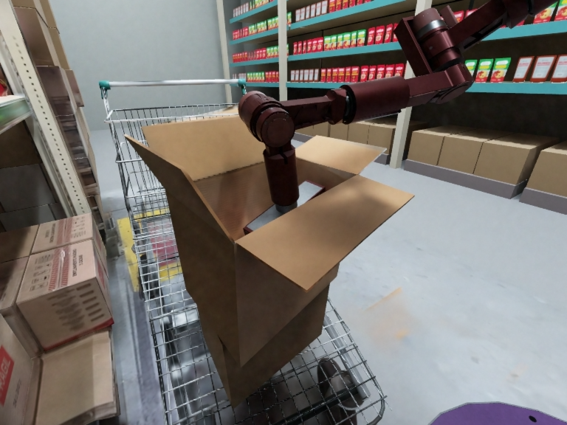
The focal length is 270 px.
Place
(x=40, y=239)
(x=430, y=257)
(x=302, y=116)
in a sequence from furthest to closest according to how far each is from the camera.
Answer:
(x=430, y=257)
(x=40, y=239)
(x=302, y=116)

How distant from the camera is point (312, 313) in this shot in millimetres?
614

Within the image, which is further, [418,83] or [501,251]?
[501,251]

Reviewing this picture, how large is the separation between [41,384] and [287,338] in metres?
0.813

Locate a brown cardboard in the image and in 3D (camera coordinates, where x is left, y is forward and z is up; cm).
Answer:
(69, 371), at (67.5, 84.2, -50.2)

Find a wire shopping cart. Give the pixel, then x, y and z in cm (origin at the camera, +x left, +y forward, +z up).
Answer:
(146, 268), at (61.5, 119.6, -25.3)

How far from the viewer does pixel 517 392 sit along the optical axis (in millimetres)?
873

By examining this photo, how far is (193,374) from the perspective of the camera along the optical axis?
0.943 metres

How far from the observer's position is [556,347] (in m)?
1.018

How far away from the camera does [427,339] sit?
105.7 centimetres

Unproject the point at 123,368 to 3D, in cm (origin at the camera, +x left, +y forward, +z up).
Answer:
(57.9, 96.6, -56.6)

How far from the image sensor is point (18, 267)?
37.80 inches

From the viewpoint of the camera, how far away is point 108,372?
857 mm

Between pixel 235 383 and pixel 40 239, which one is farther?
pixel 40 239

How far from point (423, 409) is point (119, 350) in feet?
3.591

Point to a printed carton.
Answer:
(82, 232)

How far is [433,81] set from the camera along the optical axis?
0.454m

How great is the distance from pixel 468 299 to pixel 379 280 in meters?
0.393

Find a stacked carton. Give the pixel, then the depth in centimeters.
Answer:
(24,189), 137.9 centimeters

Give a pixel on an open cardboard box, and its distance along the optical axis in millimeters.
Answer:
[239,310], 336 millimeters

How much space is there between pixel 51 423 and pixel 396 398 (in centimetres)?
99.9

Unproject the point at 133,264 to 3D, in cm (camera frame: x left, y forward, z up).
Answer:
(85.3, 151.3, -29.5)
